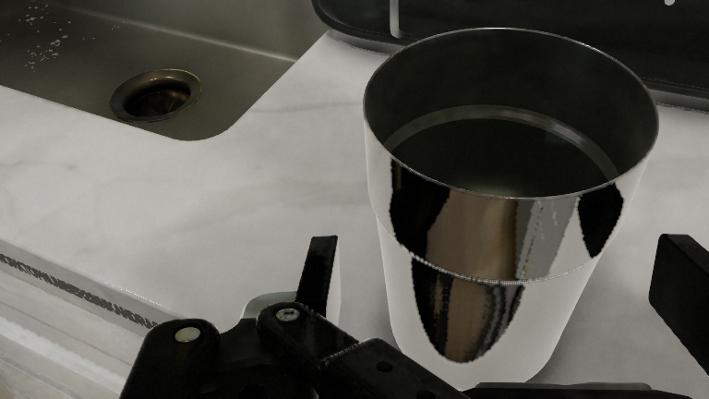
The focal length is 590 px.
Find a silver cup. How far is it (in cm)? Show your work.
Pixel: (487, 261)
Endpoints: (365, 153), (603, 250)
Apparent size = √((603 - 365)² + (250 - 153)²) = 257 px
Physical size ≈ 6.0 cm
Distance = focal length × physical size / apparent size = 590 × 6.0 / 257 = 13.8 cm
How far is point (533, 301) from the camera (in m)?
0.146
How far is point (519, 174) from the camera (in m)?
0.194
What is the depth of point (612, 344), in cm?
20.2
